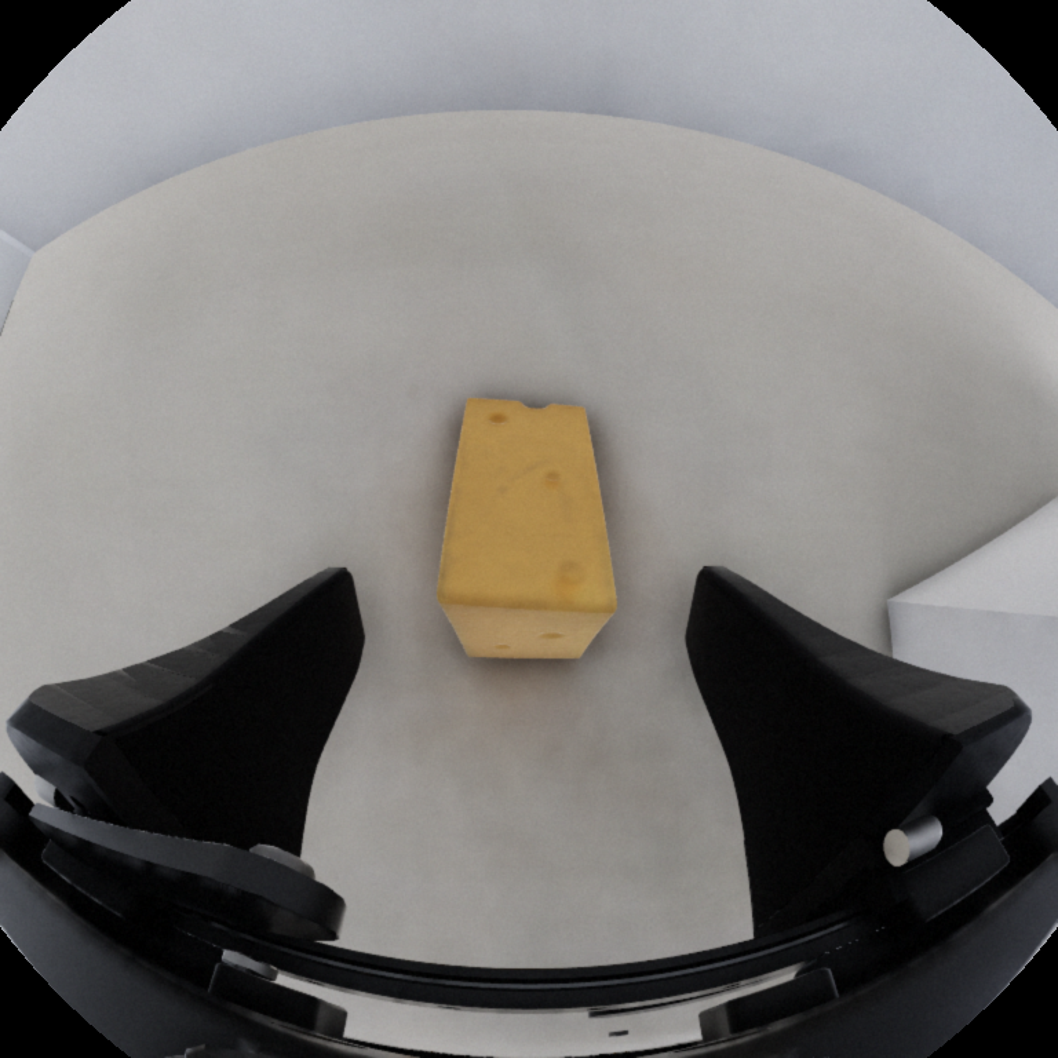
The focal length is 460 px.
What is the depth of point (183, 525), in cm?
12.9
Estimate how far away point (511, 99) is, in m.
0.135
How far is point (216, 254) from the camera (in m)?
0.136
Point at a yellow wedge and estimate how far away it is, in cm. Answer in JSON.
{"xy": [540, 520], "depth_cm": 9.5}
